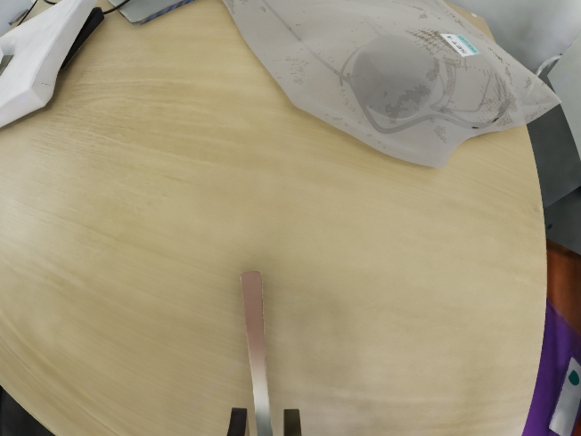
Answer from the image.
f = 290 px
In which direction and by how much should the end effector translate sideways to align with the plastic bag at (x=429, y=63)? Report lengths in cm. right: 14.5
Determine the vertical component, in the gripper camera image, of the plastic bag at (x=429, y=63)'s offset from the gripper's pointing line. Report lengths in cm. up: 23.3
